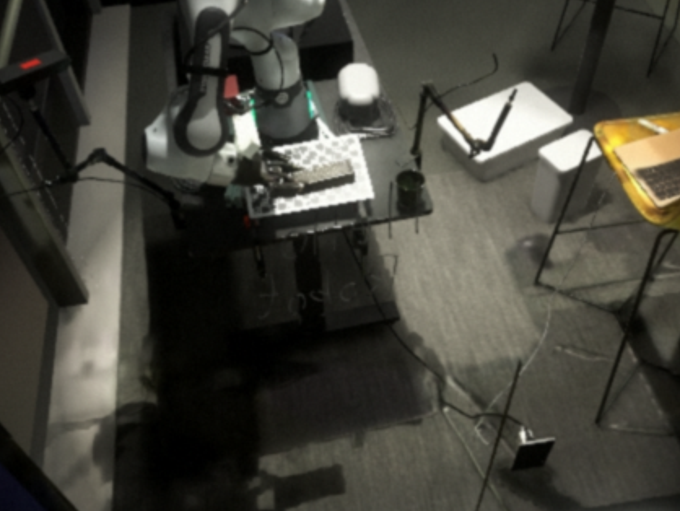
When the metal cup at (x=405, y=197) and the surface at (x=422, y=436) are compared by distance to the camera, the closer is the metal cup at (x=405, y=197).
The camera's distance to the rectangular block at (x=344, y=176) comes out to 5.0 ft.
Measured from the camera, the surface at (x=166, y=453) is 7.1 ft away.
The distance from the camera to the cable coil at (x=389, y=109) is 6.5 ft.
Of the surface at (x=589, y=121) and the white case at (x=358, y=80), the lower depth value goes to the white case at (x=358, y=80).
